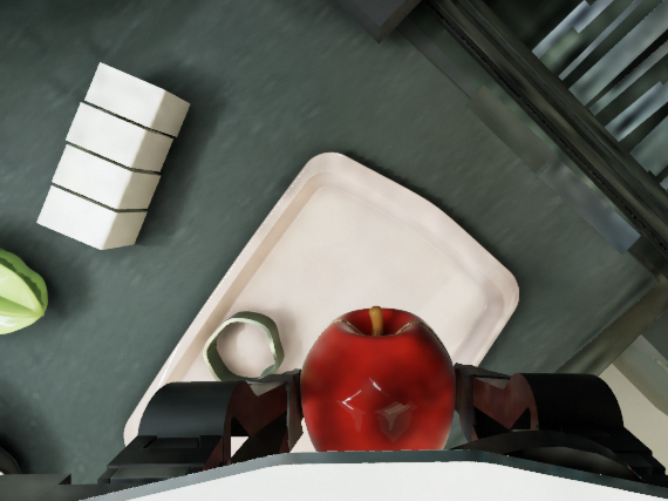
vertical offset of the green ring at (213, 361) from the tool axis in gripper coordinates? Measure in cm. Down 1.7 centimeters.
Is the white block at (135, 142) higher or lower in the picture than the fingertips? Higher.
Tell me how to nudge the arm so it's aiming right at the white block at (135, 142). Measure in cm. Left 12.8 centimeters / up 10.5 centimeters.
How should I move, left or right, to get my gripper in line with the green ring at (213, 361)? Left.
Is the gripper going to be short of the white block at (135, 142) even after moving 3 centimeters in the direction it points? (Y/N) Y.
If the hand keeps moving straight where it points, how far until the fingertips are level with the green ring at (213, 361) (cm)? Around 10.0 centimeters.
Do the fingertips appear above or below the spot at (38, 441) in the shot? Above.
